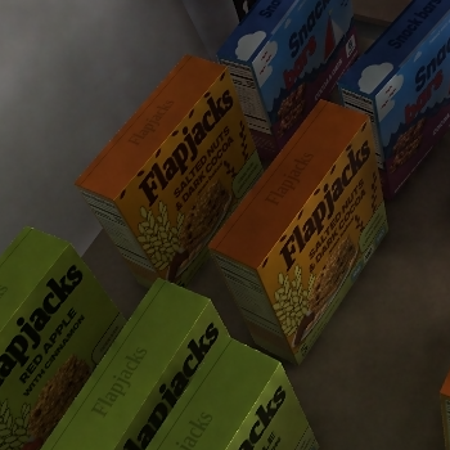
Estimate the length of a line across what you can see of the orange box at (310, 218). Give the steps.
Physical span ≈ 17.6 cm
Edges: (244, 319), (371, 126)
Apparent span = √((371 − 244)² + (319 − 126)²) = 231 px
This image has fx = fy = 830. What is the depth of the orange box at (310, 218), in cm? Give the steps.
Distance from the camera = focal length × physical span / apparent span = 830 × 17.6 / 231 = 63.2 cm
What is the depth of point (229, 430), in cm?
49.7
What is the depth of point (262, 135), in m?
0.78
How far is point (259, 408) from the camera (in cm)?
51.2
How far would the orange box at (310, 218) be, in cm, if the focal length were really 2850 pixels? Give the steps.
Distance from the camera = focal length × physical span / apparent span = 2850 × 17.6 / 231 = 217.1 cm
